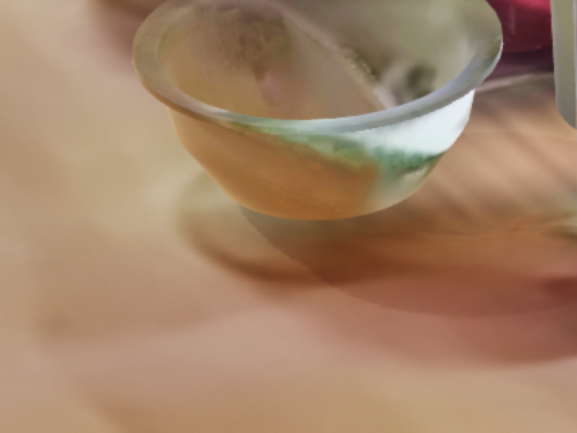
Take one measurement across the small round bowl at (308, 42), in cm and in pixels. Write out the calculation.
True size ≈ 7.0 cm
Edge pixels: (144, 89), (474, 89)
Size in the image = 474 - 144 = 330 px
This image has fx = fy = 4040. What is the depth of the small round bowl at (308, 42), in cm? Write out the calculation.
Depth = focal length × true size / size in the image = 4040 × 7.0 / 330 = 85.7 cm
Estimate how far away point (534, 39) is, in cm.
94.6
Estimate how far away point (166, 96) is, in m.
0.86
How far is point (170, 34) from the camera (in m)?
0.89
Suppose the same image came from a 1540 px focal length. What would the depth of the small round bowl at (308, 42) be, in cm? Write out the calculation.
Depth = focal length × true size / size in the image = 1540 × 7.0 / 330 = 32.7 cm
